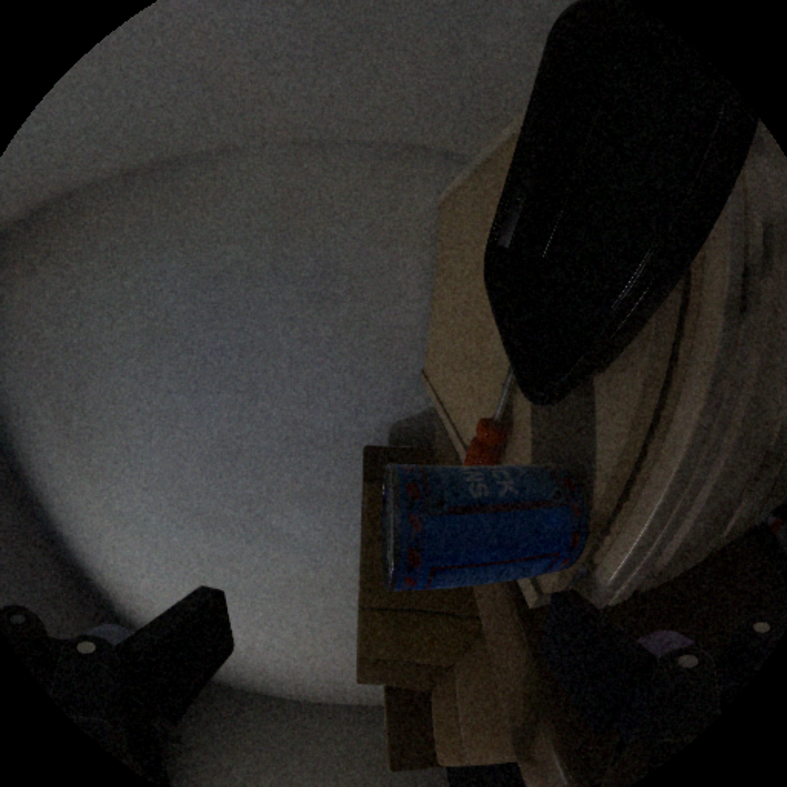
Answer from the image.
> What left-right and up-down translation of the end effector aligns it with the black tray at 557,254, leaving depth alone?
Right by 118 millimetres, up by 177 millimetres
> how far to the screwdriver from gripper tips in each direction
Right by 82 millimetres, up by 37 millimetres, forward by 184 millimetres
> whats the distance gripper tips -> the surface at 580,532
126 millimetres
> Advance the TCP 200 millimetres along its approach direction: would it remain short of the black tray? True or false?
False
> In the end effector's frame, what displacement reaches the surface at 721,357?
Right by 166 millimetres, up by 84 millimetres, forward by 8 millimetres
> How should the TCP move vertically in its camera image, up or down, to point straight at the blue canister?
Up
